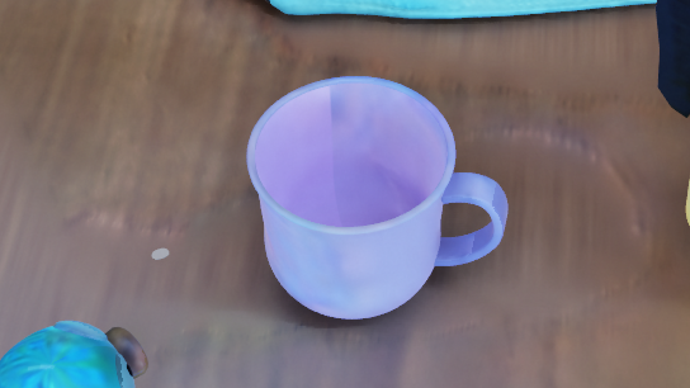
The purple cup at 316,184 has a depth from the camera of 16 inches.
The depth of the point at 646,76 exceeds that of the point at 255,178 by 3 inches.
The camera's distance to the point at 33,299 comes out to 16 inches.
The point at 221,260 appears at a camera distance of 16 inches.
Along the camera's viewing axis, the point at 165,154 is 17 inches out.
